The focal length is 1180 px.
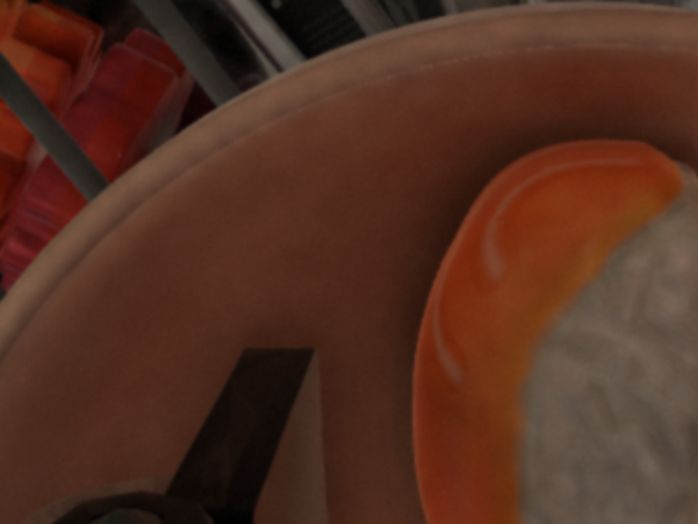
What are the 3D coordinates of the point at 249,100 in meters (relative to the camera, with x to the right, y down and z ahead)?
(-0.007, -0.012, 0.088)

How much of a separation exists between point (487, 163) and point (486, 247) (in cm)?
2.3

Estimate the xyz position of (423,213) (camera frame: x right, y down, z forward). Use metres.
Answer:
(0.009, -0.006, 0.143)

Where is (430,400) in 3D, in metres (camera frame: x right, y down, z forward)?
(0.009, 0.015, 0.125)

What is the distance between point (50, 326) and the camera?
110mm

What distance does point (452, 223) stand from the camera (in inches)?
5.67

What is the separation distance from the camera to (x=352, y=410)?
0.153m

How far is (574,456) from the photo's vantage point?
0.393 ft

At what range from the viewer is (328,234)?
5.59 inches

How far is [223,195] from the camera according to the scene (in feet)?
0.408

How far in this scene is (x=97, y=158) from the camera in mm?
523

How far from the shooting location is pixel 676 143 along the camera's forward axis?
0.431 ft

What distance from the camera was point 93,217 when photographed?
0.092m
